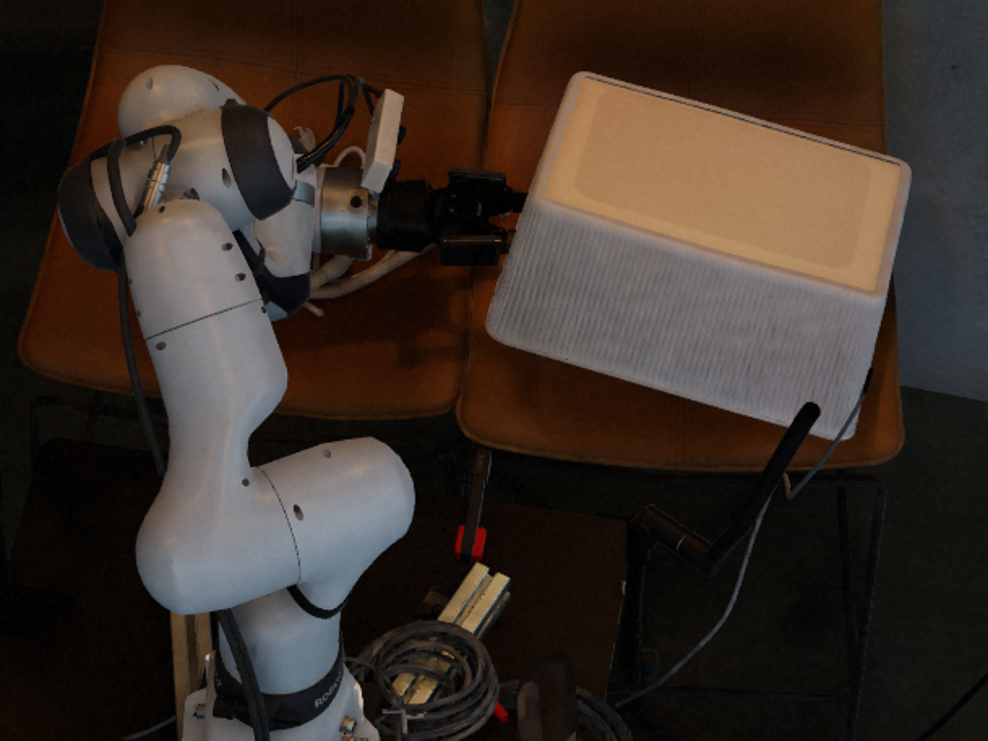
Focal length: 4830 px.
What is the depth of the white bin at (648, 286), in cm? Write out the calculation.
Actual size ≈ 36.2 cm
Edge pixels: (525, 201), (885, 305)
Size in the image = √((885 - 525)² + (305 - 201)²) = 375 px
Distance from the camera = focal length × actual size / size in the image = 4830 × 36.2 / 375 = 466.3 cm
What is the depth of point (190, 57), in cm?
510.6
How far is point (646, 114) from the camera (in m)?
4.856
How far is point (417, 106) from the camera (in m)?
5.093
